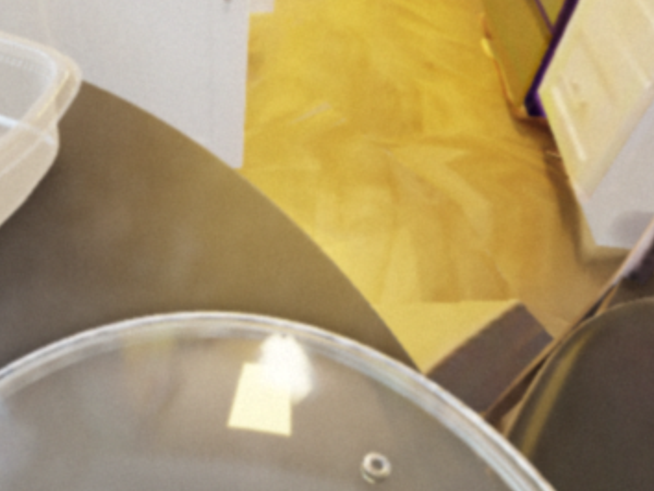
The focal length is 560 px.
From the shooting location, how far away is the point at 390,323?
121.7 centimetres

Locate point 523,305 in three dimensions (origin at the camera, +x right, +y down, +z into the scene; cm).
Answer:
(39.3, 13.2, 130.8)

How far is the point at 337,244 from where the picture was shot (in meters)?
1.358

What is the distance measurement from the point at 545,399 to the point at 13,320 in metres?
0.508

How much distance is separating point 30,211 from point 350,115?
4.982 ft

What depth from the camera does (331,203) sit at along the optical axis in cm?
145.7

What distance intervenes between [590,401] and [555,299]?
77.6 centimetres

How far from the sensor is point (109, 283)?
26.0cm

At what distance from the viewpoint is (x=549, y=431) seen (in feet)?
1.848

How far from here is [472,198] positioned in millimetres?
1541

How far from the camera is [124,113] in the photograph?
36.0 centimetres

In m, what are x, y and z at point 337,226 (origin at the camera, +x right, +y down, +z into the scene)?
(0.006, -0.044, 1.402)

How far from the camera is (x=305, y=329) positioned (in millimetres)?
244

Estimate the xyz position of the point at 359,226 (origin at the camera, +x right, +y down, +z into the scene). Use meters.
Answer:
(0.058, -0.044, 1.413)

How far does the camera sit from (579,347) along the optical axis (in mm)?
638
